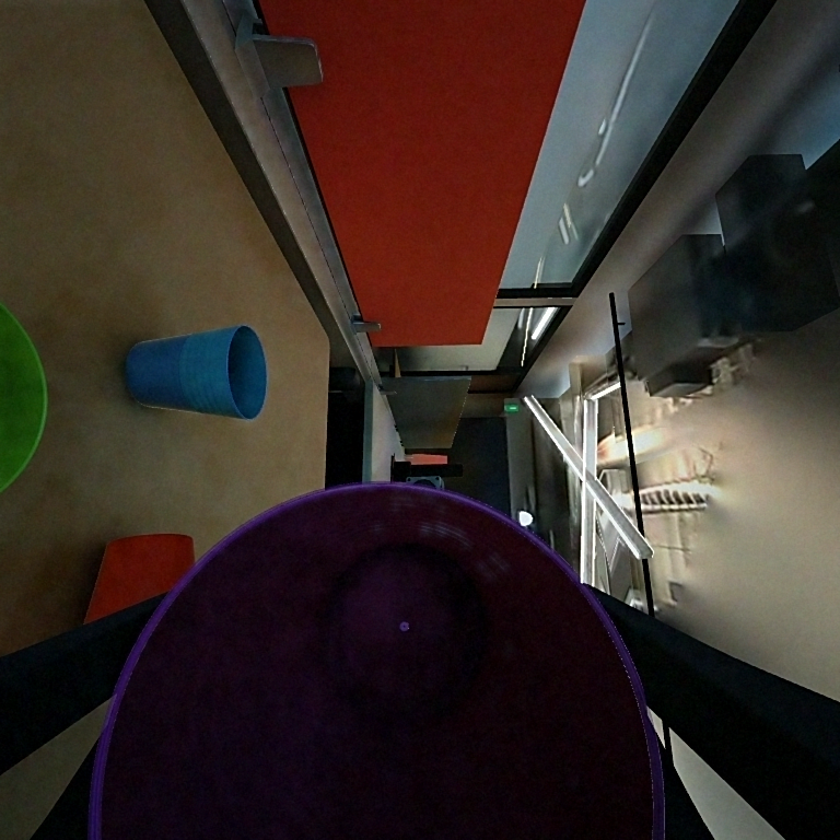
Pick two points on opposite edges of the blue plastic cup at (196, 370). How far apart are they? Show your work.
Actual size ≈ 6.2 cm
Edge pixels: (196, 332), (196, 413)
Size in pixels = 413 − 332 = 81 px
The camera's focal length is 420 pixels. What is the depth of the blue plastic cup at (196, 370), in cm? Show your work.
Distance = focal length × actual size ÷ size in pixels = 420 × 6.2 ÷ 81 = 32.1 cm
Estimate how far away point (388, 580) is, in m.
0.139
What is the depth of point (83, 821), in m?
0.057
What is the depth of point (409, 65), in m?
0.433
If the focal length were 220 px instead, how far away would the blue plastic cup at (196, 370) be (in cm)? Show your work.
Distance = focal length × actual size ÷ size in pixels = 220 × 6.2 ÷ 81 = 16.8 cm
